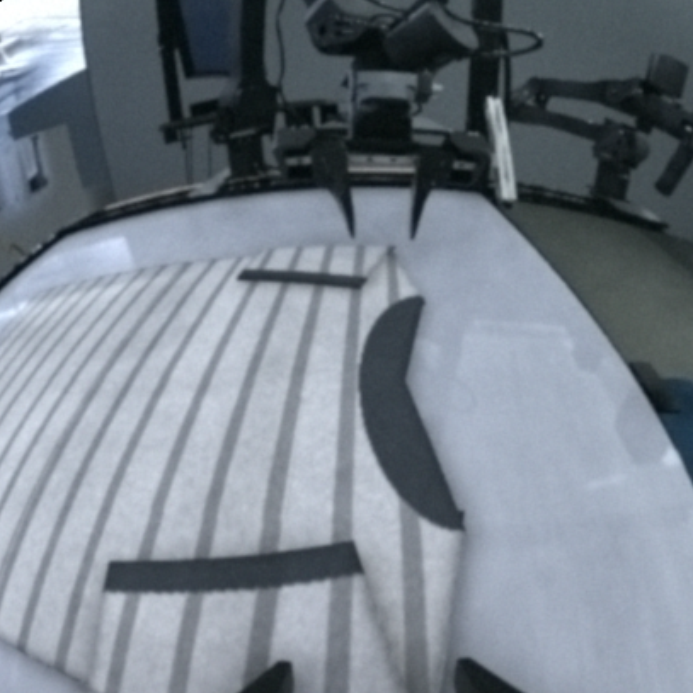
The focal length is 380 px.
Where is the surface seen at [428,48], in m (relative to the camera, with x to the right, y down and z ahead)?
(0.063, -0.253, 0.244)

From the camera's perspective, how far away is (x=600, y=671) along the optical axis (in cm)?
7.5

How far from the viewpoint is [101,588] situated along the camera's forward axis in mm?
105

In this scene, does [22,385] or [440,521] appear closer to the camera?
[440,521]

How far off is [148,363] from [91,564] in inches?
5.13

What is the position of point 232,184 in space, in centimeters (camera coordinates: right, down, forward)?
(-19.2, -28.1, 58.8)

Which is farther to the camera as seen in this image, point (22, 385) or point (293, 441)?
point (22, 385)

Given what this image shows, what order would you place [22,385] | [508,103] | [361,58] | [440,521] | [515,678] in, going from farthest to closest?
[508,103] → [361,58] → [22,385] → [440,521] → [515,678]

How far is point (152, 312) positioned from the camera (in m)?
0.27

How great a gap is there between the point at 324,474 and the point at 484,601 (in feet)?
0.27

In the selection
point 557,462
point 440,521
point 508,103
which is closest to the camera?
point 440,521

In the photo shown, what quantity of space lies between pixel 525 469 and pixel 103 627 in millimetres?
190

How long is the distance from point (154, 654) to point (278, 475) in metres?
0.09

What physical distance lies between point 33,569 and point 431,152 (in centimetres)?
36.8

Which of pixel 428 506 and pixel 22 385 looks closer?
pixel 428 506

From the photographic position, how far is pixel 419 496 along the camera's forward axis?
0.453ft

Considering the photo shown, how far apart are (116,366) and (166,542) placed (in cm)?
13.8

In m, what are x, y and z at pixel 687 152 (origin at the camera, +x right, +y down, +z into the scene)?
(0.474, -0.313, 0.338)

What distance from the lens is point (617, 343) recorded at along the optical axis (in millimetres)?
1500

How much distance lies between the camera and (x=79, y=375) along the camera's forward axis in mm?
214

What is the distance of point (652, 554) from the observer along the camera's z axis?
4.23 inches

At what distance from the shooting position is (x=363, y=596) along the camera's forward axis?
0.10 meters

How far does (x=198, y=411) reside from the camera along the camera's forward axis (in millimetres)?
181
